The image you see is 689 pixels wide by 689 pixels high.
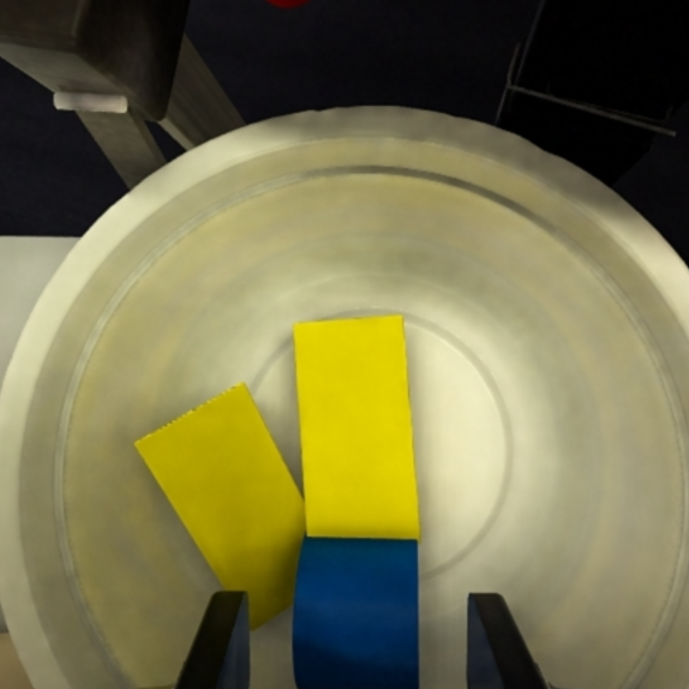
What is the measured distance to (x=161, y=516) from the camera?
0.176 m

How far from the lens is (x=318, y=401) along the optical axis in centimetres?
17.2

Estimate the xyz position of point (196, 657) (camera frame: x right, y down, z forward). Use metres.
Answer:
(-0.024, 0.051, 0.109)

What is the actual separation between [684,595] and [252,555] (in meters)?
0.100

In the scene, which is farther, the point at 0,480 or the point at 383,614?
the point at 383,614

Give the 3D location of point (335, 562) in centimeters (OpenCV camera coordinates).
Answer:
(-0.2, 5.4, 16.4)

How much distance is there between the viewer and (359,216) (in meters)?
0.162

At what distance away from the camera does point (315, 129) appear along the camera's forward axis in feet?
0.428

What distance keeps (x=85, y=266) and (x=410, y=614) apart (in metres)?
0.108

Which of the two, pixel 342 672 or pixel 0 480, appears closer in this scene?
pixel 0 480

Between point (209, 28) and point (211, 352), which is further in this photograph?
point (209, 28)

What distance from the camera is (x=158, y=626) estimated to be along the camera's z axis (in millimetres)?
158

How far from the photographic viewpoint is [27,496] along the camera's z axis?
0.452ft

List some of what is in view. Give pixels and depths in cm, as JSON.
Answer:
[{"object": "yellow block", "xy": [355, 487], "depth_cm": 17.1}, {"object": "blue block", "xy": [349, 650], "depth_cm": 15.6}]

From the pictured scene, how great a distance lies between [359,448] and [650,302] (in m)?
0.080

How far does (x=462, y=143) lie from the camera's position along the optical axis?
12.7 cm

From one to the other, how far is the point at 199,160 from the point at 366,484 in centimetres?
9.1

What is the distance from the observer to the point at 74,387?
144mm
